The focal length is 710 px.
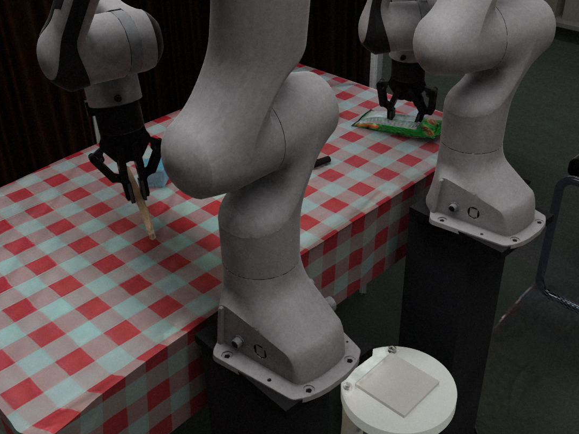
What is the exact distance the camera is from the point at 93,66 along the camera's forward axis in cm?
99.4

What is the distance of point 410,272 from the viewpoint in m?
1.43

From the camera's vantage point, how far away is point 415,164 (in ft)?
4.90

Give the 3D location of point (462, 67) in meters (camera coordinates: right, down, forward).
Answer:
(0.275, -0.237, 1.115)

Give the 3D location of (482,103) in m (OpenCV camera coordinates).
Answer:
(0.325, -0.190, 1.180)

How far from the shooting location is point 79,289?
1.17 m

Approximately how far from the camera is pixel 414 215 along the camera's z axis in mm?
1332

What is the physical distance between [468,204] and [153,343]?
23.41 inches

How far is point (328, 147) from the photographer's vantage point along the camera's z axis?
1566mm

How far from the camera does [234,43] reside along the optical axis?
75.5 cm

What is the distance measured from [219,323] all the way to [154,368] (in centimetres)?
13.7

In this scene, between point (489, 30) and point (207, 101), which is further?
point (489, 30)

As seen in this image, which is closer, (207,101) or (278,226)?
(207,101)

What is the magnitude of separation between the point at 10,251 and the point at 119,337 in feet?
1.08

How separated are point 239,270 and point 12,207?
656 mm

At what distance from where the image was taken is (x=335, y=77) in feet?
6.22

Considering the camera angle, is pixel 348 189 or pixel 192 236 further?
pixel 348 189
